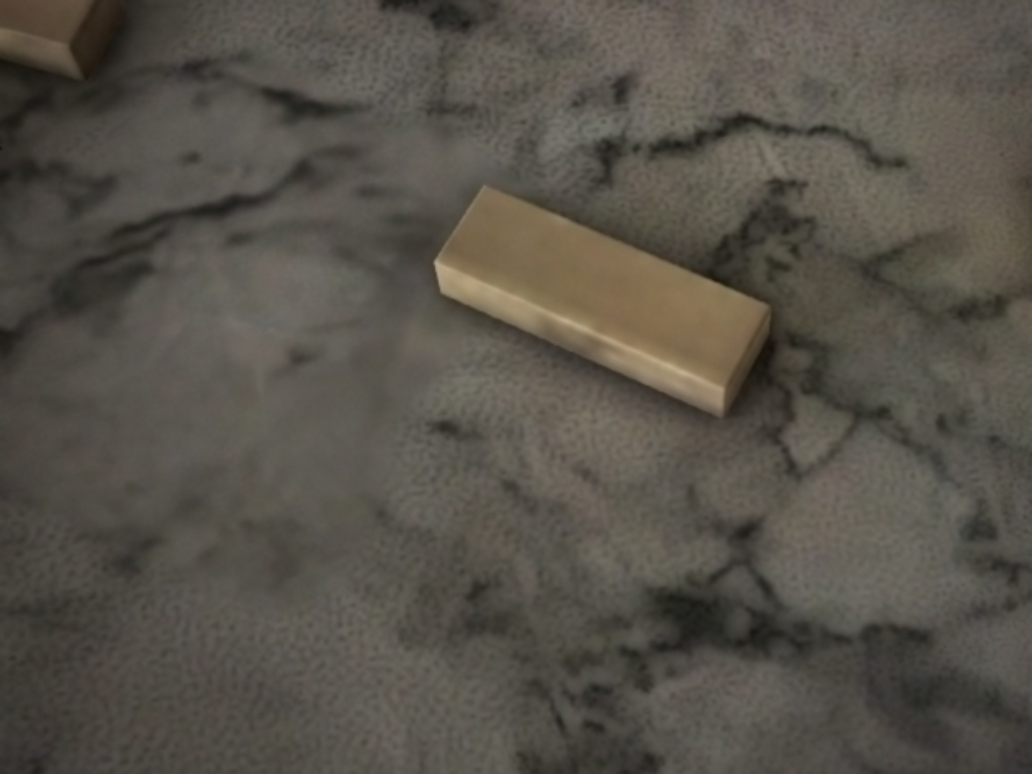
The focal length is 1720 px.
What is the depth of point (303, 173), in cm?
43.2
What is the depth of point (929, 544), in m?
0.384
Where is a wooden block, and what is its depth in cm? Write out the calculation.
Pixel: (516, 245)
Edge pixels: (453, 231), (752, 364)
Span in the image = sqrt((752 - 453)^2 + (364 - 231)^2) = 327 px
Actual span: about 7.7 cm
Distance = focal length * actual span / span in the image = 1720 * 7.7 / 327 = 40.5 cm
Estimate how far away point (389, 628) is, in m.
0.377
